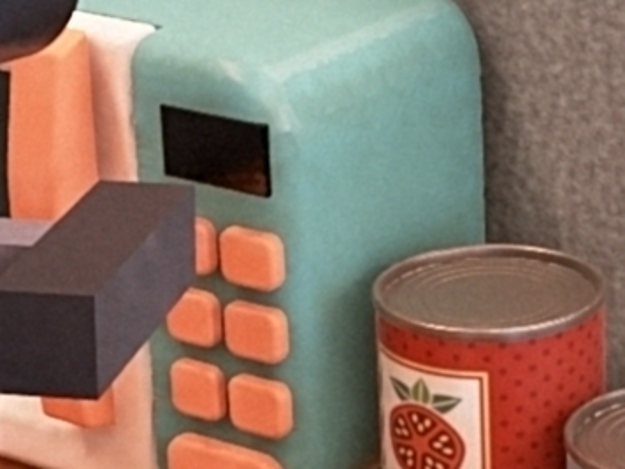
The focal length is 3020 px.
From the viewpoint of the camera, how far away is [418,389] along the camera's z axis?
0.843 m

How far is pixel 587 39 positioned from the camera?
88.9cm

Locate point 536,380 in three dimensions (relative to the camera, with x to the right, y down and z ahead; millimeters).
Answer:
(62, 40, 836)

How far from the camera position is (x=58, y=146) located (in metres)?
0.873

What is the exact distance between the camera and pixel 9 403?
95.1 centimetres

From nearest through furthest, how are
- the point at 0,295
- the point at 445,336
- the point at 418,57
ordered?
the point at 0,295
the point at 445,336
the point at 418,57

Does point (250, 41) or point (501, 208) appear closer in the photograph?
point (250, 41)

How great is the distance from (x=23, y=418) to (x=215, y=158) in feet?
0.437

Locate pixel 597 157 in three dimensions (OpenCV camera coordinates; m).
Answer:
(0.085, -0.023, 0.900)

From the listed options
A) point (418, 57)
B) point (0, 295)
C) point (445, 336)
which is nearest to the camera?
point (0, 295)

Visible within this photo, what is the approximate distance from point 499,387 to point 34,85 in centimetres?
16.2

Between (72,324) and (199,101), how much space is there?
189mm

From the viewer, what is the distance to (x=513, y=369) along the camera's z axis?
0.833m

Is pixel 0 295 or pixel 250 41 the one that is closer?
pixel 0 295

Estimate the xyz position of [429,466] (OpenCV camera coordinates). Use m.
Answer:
(0.033, 0.065, 0.850)

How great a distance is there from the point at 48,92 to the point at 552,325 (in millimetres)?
162

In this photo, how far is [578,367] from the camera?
0.843 metres

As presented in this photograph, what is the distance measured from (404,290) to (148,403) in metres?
0.093

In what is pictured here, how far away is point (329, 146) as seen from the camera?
857 millimetres

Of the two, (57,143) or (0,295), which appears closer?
(0,295)

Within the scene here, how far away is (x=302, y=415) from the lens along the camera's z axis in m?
0.874

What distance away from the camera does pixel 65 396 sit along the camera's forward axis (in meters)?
0.682

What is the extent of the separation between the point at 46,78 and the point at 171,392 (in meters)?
0.102
